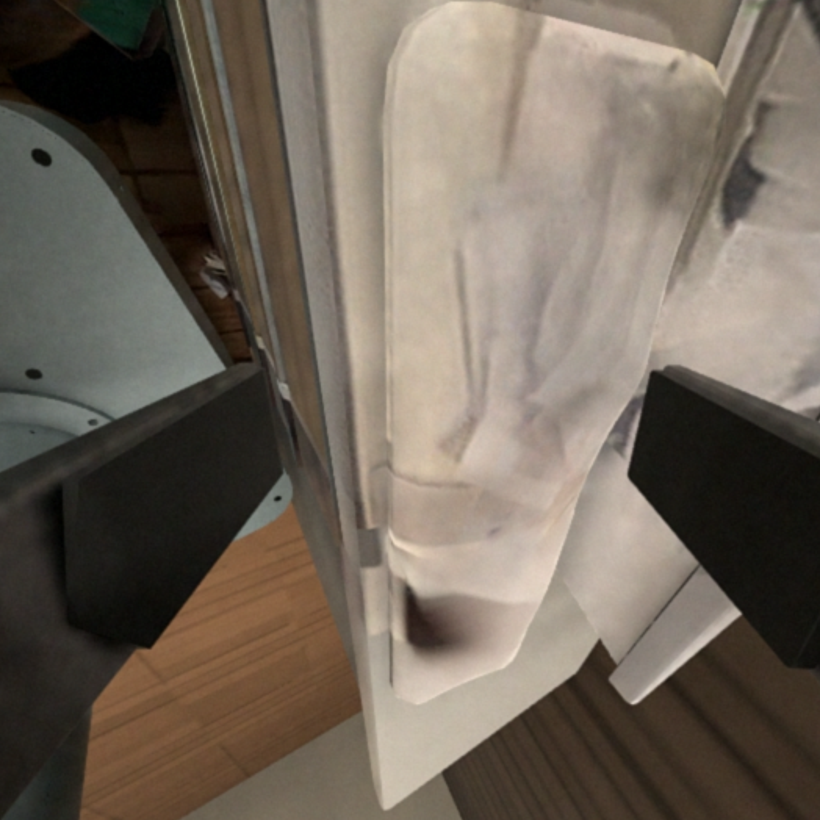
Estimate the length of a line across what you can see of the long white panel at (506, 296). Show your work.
Actual size ≈ 31.4 cm
Edges: (406, 701), (575, 23)
Size in pixels = √((575 − 406)² + (701 − 23)²) = 699 px
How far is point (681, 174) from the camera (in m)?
0.102
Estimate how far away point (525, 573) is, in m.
0.185
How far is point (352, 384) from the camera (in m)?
0.125
